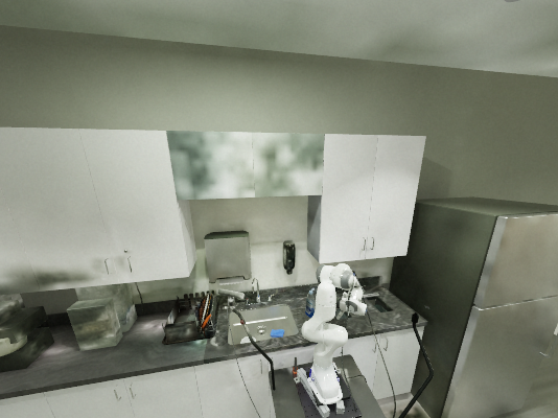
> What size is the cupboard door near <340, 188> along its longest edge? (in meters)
0.93 m
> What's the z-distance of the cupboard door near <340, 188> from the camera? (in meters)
1.55 m
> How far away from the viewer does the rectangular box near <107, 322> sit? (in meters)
1.45 m
